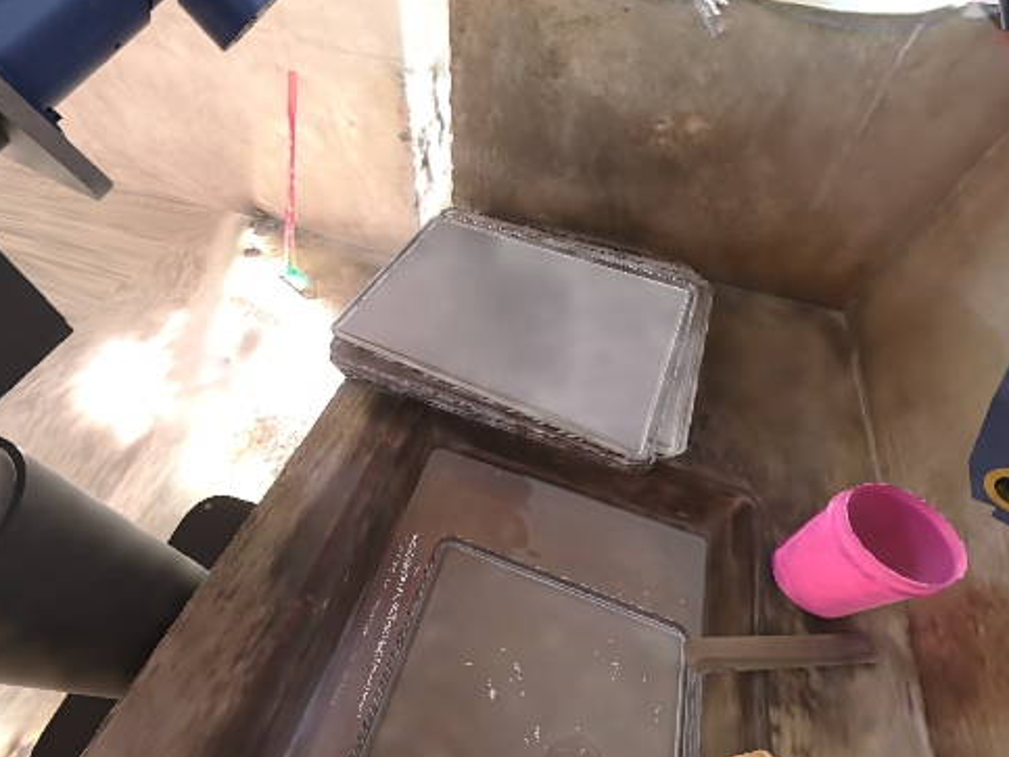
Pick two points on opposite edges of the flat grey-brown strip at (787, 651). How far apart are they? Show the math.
True size ≈ 18.4 cm
Opposite edges: (683, 656), (871, 648)
Apparent size = √((871 − 683)² + (656 − 648)²) = 188 px
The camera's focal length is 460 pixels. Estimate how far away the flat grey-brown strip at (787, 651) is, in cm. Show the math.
Depth = focal length × true size / apparent size = 460 × 18.4 / 188 = 45.0 cm
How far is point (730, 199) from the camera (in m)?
0.693
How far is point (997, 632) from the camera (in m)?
0.383
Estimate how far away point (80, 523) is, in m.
0.406
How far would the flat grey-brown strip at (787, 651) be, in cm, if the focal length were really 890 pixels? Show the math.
Depth = focal length × true size / apparent size = 890 × 18.4 / 188 = 87.1 cm
